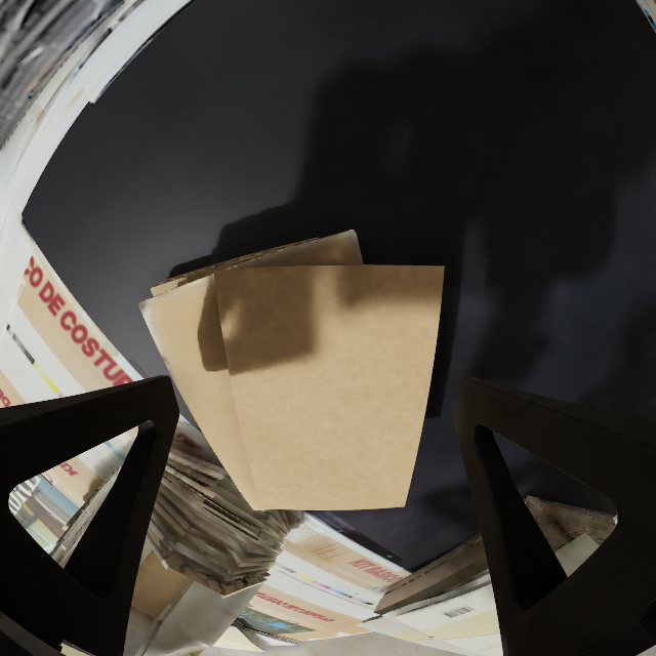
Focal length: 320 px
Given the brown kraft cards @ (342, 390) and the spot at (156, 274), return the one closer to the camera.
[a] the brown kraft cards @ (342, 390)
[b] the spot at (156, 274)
a

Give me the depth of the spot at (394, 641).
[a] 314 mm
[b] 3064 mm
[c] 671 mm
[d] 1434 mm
a

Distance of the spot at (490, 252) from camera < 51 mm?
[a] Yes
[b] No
b

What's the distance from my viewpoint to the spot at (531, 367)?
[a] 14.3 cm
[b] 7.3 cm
a

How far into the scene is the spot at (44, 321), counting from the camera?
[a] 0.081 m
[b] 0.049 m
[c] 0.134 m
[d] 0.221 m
c

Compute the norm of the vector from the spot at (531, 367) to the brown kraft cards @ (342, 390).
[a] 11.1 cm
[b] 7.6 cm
a

